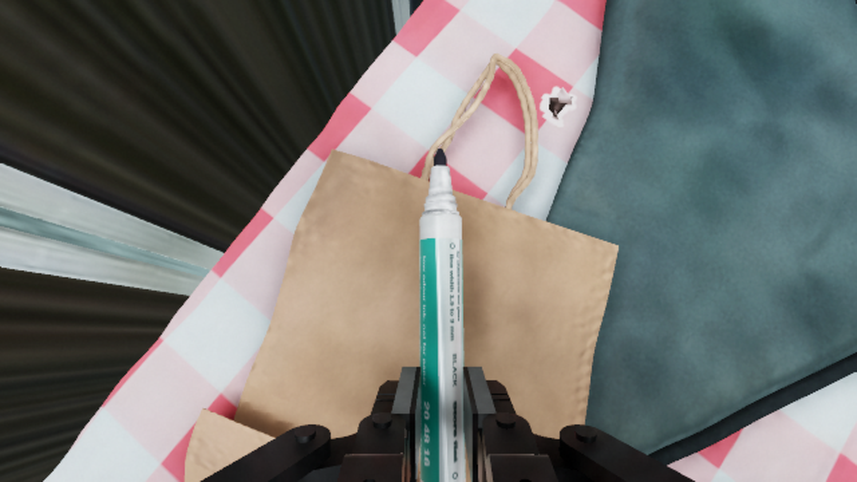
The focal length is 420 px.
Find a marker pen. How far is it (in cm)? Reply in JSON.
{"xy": [446, 328], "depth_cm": 14.6}
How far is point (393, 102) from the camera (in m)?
0.241
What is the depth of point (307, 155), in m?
0.235
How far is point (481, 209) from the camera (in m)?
0.204
